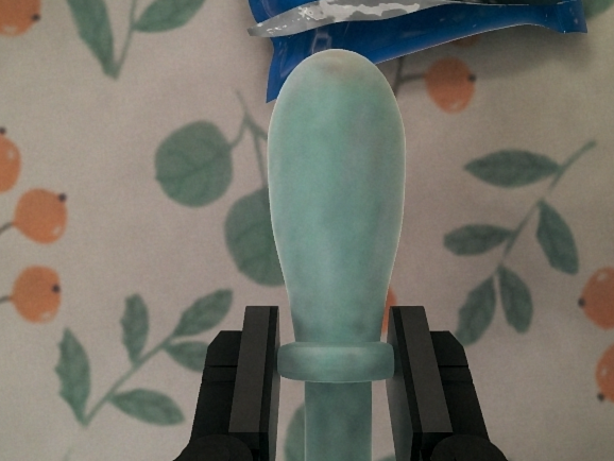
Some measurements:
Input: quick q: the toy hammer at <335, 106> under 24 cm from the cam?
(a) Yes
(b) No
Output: (a)
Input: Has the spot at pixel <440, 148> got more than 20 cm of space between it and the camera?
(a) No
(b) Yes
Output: (b)
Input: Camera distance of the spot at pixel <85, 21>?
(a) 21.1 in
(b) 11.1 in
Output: (b)
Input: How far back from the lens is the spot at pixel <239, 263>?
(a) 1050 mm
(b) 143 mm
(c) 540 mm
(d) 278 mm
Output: (d)
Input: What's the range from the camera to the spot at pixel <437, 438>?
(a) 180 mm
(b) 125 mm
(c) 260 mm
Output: (b)
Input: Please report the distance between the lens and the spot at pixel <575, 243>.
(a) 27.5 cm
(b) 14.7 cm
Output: (a)
